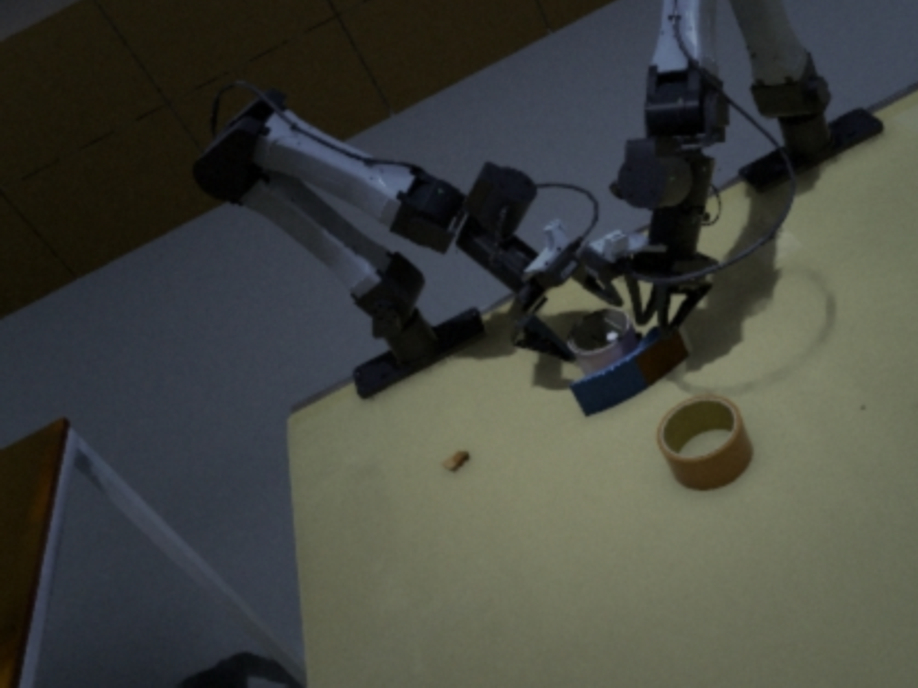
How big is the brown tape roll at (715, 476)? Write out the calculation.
Actual span ≈ 10.0 cm
Edges: (686, 401), (724, 486)
Span in the image = √((724 − 686)² + (486 − 401)²) = 93 px
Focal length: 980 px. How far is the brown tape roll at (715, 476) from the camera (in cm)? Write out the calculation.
Depth = focal length × actual span / span in the image = 980 × 10.0 / 93 = 105.4 cm
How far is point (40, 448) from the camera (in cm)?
161.9
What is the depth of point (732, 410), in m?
1.02
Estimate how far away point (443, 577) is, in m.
1.07
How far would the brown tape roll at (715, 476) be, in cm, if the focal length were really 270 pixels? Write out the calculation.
Depth = focal length × actual span / span in the image = 270 × 10.0 / 93 = 29.0 cm
